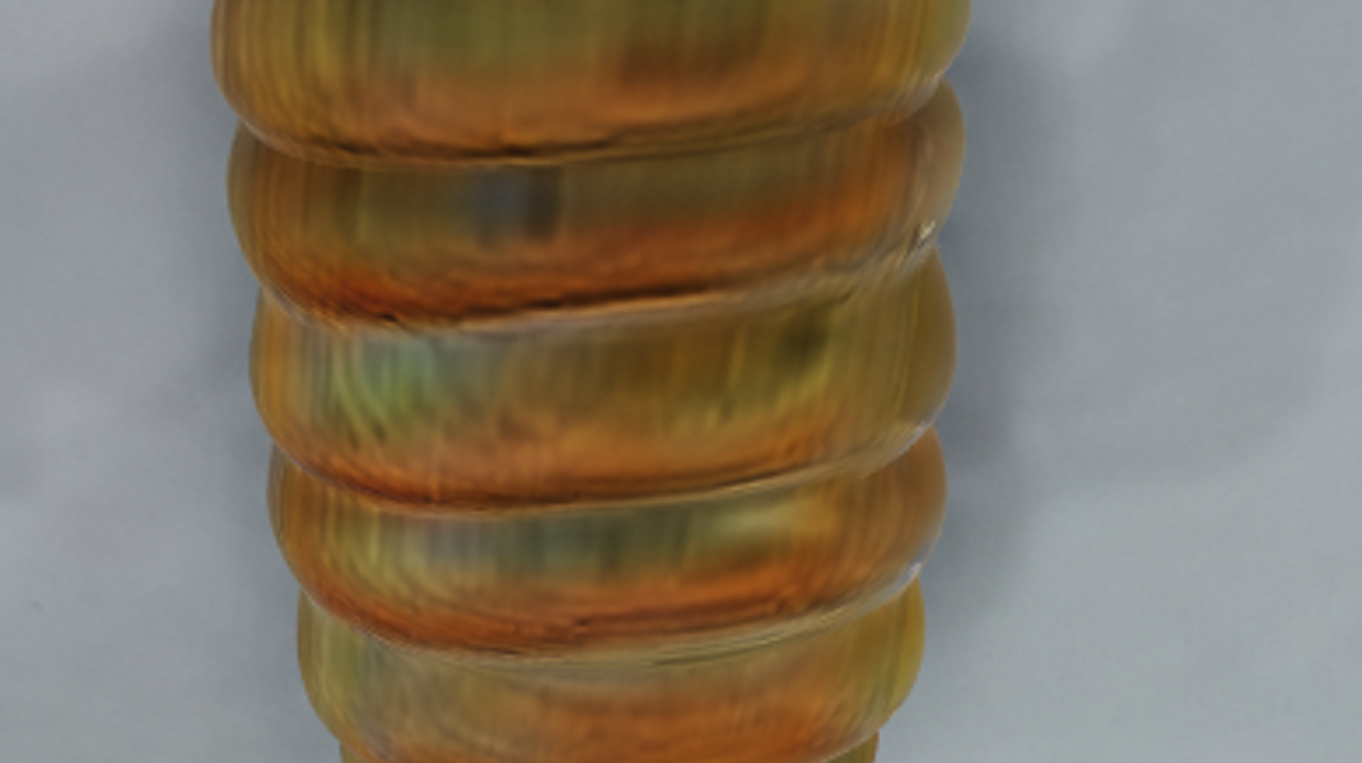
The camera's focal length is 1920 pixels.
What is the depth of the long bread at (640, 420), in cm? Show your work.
Physical size ≈ 6.1 cm
Endpoints: (263, 420), (934, 420)
Apparent size = 934 − 263 = 671 px
Depth = focal length × physical size ÷ apparent size = 1920 × 6.1 ÷ 671 = 17.5 cm
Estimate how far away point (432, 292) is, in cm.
15.9
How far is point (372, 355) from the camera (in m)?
0.167
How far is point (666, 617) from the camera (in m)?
0.177
